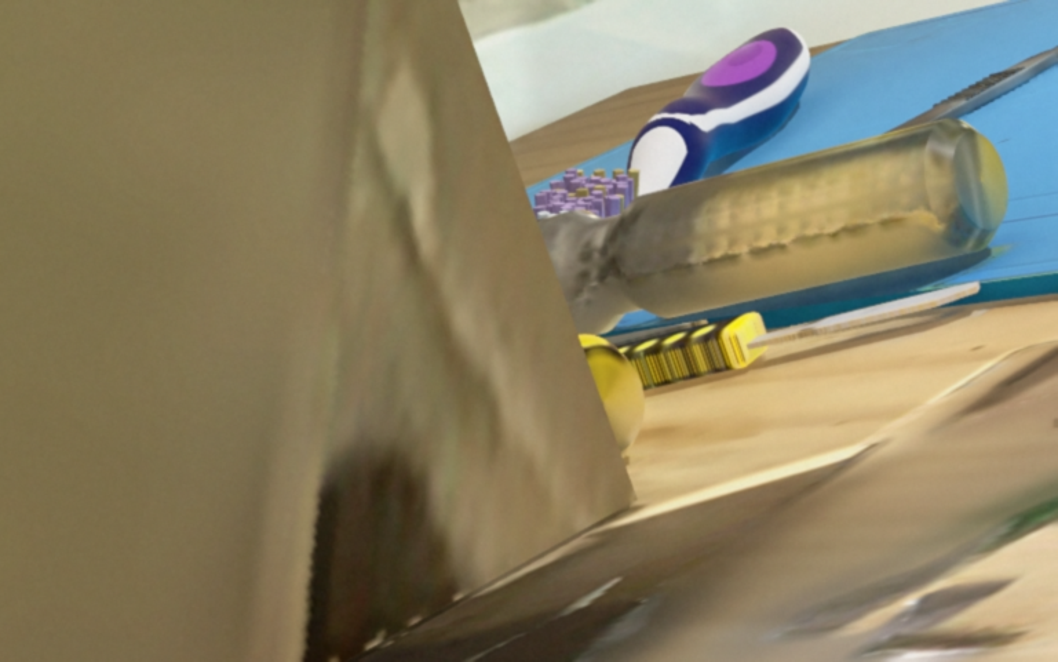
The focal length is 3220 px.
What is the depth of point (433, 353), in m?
0.38
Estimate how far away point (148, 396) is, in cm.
35.9
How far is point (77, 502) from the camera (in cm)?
35.2
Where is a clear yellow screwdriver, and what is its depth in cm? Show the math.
Location: (864, 206)
Endpoints: (763, 164), (794, 290)
Size in pixels = √((794 − 763)² + (290 − 164)²) = 130 px
True size ≈ 1.9 cm
Depth = focal length × true size ÷ size in pixels = 3220 × 1.9 ÷ 130 = 47.1 cm
